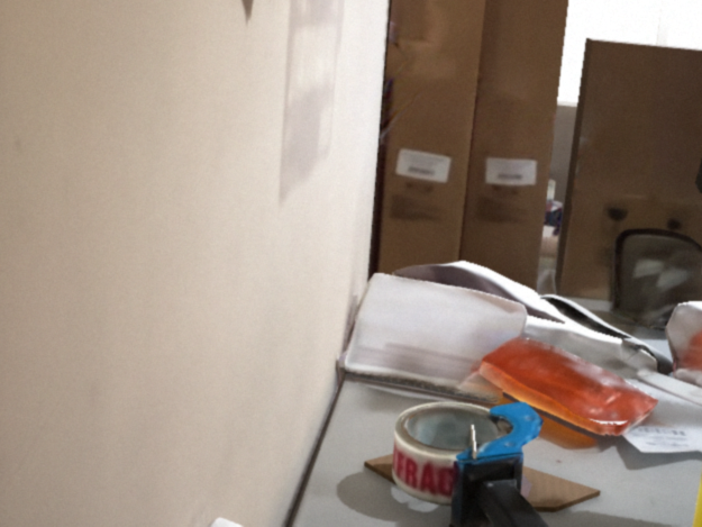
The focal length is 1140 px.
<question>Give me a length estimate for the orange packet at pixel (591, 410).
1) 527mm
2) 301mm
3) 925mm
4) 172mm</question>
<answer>4</answer>
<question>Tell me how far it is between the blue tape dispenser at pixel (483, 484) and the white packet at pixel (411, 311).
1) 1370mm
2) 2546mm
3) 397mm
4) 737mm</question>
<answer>3</answer>
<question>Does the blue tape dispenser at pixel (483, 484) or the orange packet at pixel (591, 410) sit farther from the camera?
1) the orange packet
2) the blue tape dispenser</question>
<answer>1</answer>
